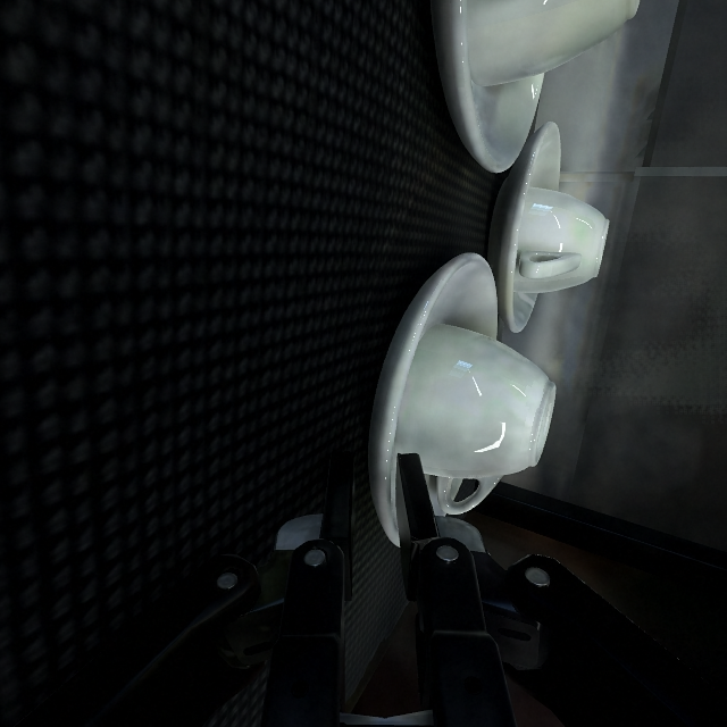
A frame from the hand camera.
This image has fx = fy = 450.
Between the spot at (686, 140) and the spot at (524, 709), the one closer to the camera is the spot at (524, 709).
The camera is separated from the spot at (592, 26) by 14 cm.
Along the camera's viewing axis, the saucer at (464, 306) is 20 cm out.
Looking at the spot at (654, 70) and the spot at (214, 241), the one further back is the spot at (654, 70).
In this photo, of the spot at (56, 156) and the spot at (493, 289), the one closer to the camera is the spot at (56, 156).
